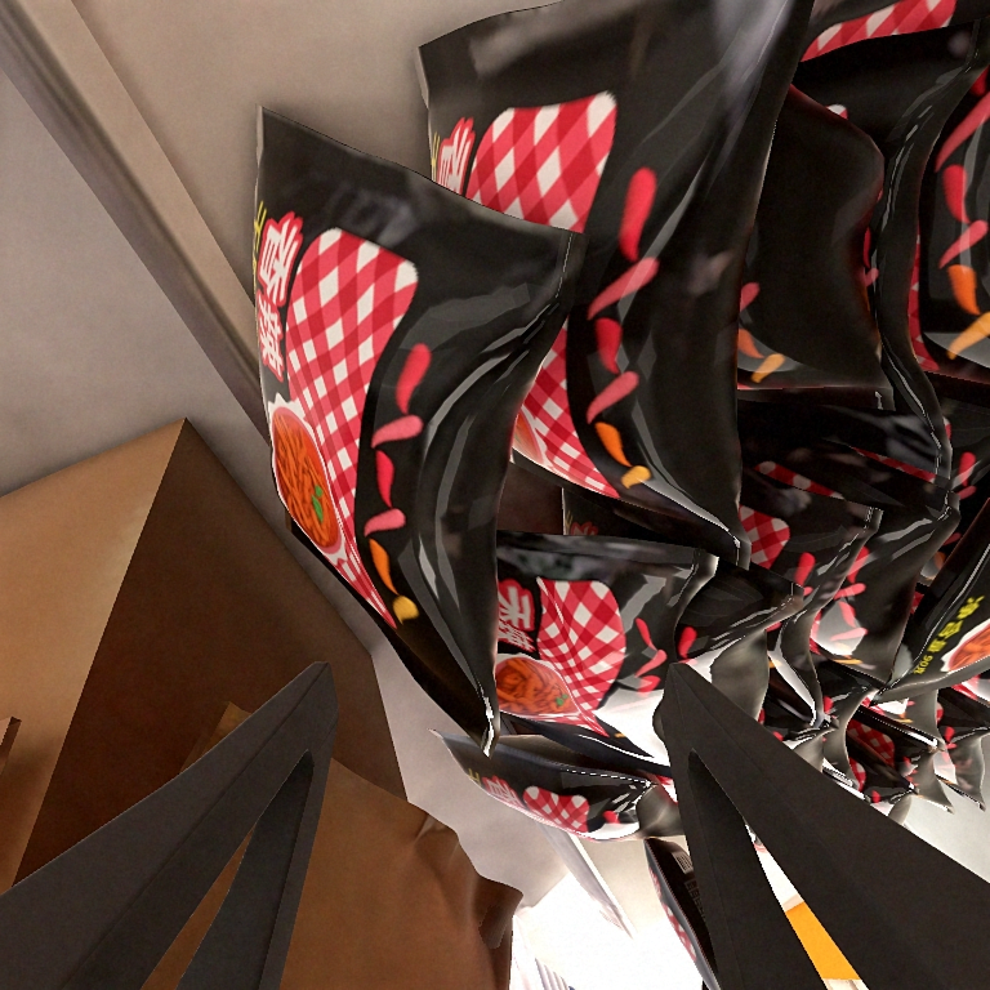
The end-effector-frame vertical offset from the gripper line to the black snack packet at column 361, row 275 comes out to 6.6 centimetres up.
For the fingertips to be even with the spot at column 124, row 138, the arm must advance 11.7 centimetres.
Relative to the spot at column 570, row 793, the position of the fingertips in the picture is higher.
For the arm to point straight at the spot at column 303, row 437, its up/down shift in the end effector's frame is 1.7 centimetres up.
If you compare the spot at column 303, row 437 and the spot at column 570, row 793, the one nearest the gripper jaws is the spot at column 303, row 437.
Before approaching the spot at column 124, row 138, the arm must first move 11.2 centimetres left and 10.0 centimetres up.
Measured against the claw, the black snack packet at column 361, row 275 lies left.
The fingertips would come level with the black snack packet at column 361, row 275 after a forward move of 7.6 centimetres.
